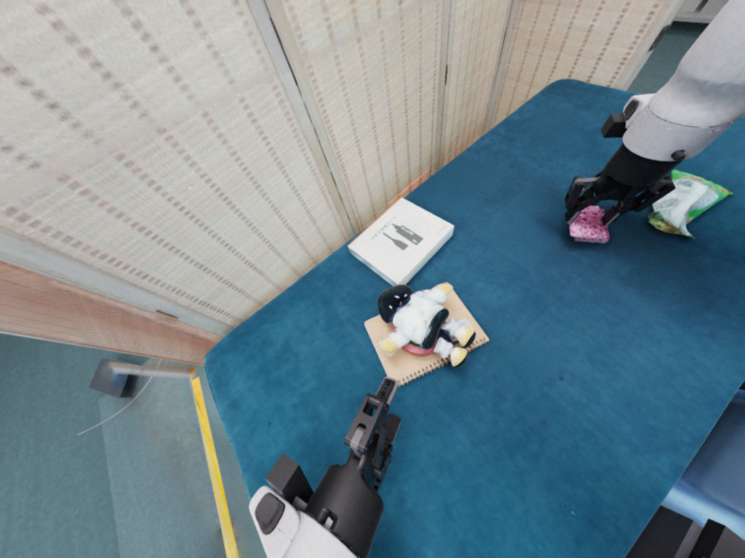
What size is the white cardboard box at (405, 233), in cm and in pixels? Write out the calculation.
True size ≈ 20.7 cm
Endpoints: (371, 270), (427, 211)
Apparent size = √((427 - 371)² + (270 - 211)²) = 81 px
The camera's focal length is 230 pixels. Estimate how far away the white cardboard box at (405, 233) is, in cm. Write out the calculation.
Depth = focal length · true size / apparent size = 230 · 20.7 / 81 = 58.8 cm
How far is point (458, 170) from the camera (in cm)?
67.3
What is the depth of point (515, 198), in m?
0.589
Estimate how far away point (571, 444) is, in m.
0.360
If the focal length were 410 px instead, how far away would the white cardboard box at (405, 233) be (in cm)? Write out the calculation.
Depth = focal length · true size / apparent size = 410 · 20.7 / 81 = 104.8 cm
